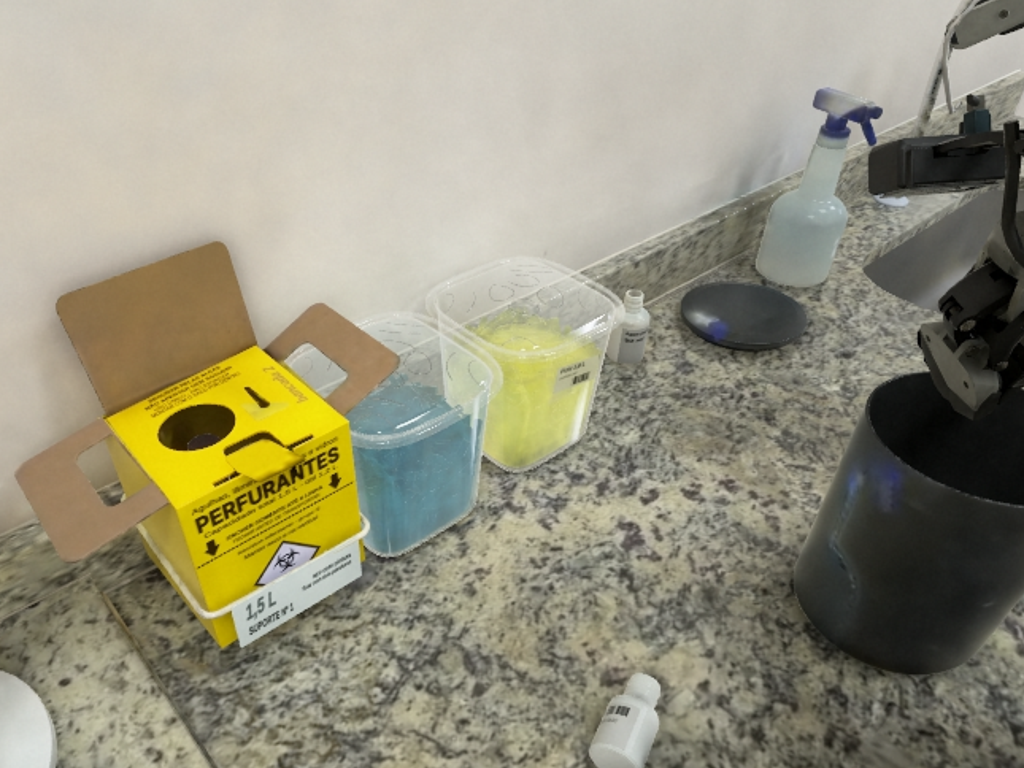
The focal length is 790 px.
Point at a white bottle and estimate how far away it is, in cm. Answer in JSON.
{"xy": [612, 743], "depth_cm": 46.1}
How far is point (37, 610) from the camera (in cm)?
54.3
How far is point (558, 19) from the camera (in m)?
0.638
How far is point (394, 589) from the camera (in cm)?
58.9
